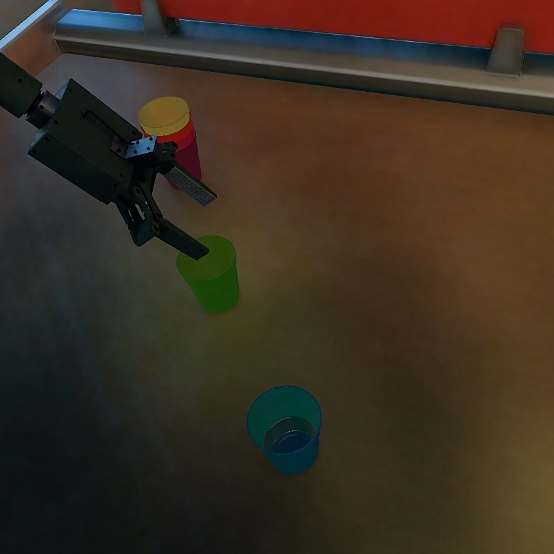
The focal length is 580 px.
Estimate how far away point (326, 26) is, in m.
1.045
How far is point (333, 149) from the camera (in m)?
0.971
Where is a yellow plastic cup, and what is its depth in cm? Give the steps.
Location: (156, 112)
Edges: (140, 123), (188, 107)
Size in pixels = √((188 − 140)² + (123 − 107)²) = 51 px
Real size ≈ 7.5 cm
Depth = focal length × real size / size in pixels = 580 × 7.5 / 51 = 85.3 cm
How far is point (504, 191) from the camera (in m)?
0.867
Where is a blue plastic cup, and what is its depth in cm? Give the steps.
Location: (278, 436)
Edges: (261, 394), (316, 457)
Size in pixels = √((316 − 261)² + (457 − 394)²) = 84 px
Real size ≈ 9.1 cm
Depth = focal length × real size / size in pixels = 580 × 9.1 / 84 = 62.8 cm
